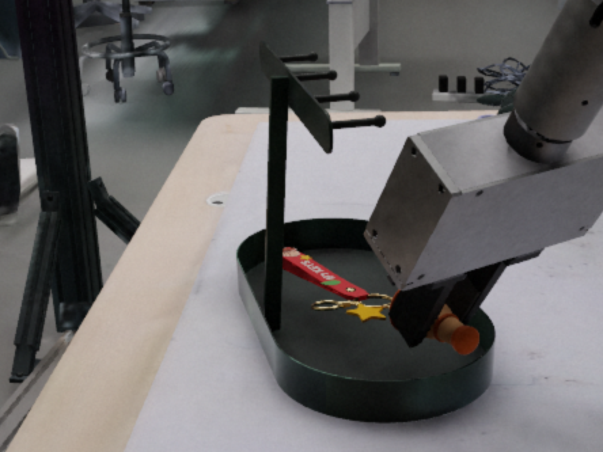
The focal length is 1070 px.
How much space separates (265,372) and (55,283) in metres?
1.518

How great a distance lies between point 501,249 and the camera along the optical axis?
62.2 centimetres

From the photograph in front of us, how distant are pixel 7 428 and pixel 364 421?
128.2 centimetres

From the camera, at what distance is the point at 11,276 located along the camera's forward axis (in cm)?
250.9

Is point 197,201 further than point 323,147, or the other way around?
point 197,201

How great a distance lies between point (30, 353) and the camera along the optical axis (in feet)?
6.561

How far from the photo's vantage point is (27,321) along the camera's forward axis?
202.8 centimetres

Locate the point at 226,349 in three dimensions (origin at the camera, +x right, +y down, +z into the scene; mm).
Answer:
(-55, 90, 778)

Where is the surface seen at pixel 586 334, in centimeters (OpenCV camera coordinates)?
(20.7, 7.9, 78.3)

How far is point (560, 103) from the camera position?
0.538 metres

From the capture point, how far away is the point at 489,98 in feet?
4.325

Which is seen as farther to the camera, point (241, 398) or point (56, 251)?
point (56, 251)

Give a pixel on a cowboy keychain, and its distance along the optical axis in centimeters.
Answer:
(327, 281), 79.3 centimeters

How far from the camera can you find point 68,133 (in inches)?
80.73

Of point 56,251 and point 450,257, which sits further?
point 56,251

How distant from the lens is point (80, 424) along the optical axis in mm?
725

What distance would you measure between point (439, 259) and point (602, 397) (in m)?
0.186

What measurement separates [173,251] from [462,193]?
510 millimetres
